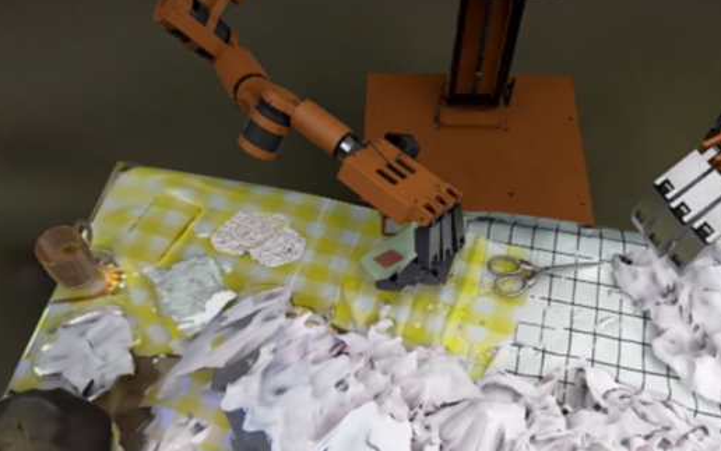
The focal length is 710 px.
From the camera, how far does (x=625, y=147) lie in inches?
92.03

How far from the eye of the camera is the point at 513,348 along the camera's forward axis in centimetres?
113.4

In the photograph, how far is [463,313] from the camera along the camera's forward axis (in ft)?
3.837

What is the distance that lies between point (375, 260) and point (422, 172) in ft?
0.563

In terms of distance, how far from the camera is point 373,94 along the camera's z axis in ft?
6.697

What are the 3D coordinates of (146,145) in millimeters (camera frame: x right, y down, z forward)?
(-718, -266, 2363)

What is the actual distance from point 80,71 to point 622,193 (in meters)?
1.910

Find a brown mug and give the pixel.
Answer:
[70,252]

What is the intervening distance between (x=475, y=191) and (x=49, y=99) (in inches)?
62.20

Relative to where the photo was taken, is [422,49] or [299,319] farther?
[422,49]

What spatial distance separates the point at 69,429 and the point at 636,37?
7.770ft

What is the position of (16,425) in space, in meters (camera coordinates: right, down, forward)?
(-0.490, 0.284, 0.977)

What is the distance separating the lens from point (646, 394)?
1063 mm

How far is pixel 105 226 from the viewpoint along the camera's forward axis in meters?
1.274

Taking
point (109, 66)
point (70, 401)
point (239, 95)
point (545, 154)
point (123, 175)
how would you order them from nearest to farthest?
point (70, 401)
point (239, 95)
point (123, 175)
point (545, 154)
point (109, 66)

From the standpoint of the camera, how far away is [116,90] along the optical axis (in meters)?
2.514

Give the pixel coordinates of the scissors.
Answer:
[552, 270]

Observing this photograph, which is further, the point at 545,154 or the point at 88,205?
the point at 88,205

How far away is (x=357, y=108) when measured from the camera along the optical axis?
2.449m
